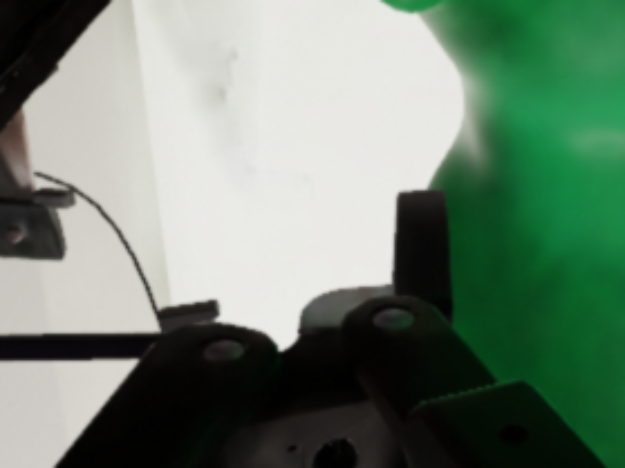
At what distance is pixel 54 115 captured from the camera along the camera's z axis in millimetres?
1569

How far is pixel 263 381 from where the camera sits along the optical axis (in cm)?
11.5

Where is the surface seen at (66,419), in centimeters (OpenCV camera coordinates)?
(-34.7, 26.6, 160.5)

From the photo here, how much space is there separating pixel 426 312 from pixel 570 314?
0.02m

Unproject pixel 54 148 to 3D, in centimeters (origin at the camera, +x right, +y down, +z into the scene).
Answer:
(-34.8, -11.4, 157.0)

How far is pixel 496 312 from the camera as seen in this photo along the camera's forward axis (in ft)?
0.47

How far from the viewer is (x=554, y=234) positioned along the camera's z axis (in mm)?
136

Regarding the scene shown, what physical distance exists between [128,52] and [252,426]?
1.69 metres

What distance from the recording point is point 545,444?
0.306 ft

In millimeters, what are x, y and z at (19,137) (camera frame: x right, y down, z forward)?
(-111, -36, 441)

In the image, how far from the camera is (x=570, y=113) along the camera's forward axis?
122mm

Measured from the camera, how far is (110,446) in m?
0.10

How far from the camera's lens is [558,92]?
0.12 metres

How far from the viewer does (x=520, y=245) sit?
0.465 ft
